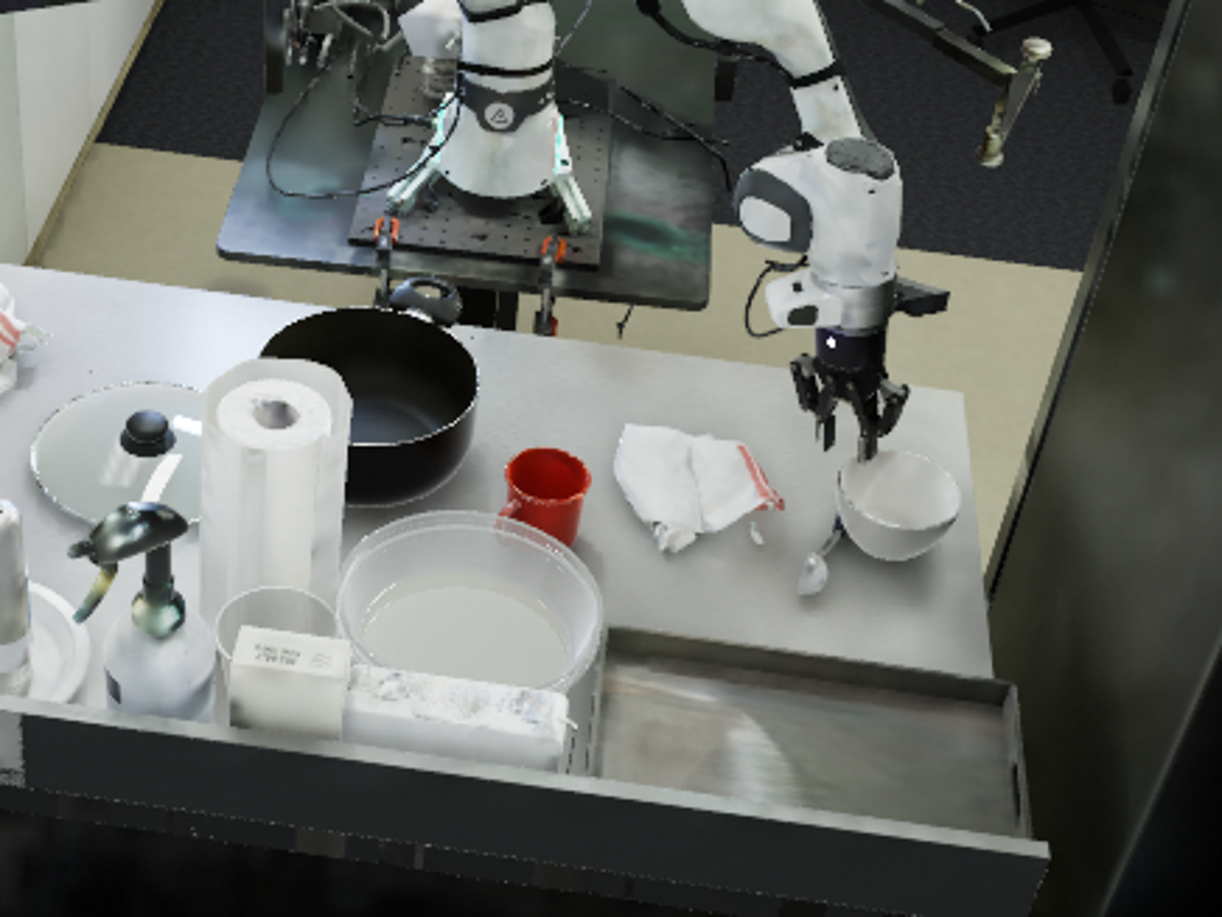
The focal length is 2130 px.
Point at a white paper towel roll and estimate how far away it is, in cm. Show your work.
Position in the image: (284, 469)
Endpoints: (273, 585), (278, 359)
Apparent size = √((278 - 273)² + (585 - 359)²) = 226 px
Real size ≈ 21.4 cm
Depth = focal length · real size / apparent size = 2130 · 21.4 / 226 = 201.7 cm
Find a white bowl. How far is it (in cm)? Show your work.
Position in the image: (887, 503)
Endpoints: (838, 504), (961, 504)
Apparent size = 961 - 838 = 123 px
Real size ≈ 13.3 cm
Depth = focal length · real size / apparent size = 2130 · 13.3 / 123 = 230.3 cm
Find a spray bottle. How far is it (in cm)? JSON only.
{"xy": [152, 635], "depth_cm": 188.0}
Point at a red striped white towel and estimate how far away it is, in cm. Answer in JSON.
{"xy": [727, 483], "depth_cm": 231.8}
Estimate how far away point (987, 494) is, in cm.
383.1
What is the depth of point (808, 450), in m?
2.421
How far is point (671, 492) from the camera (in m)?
2.309
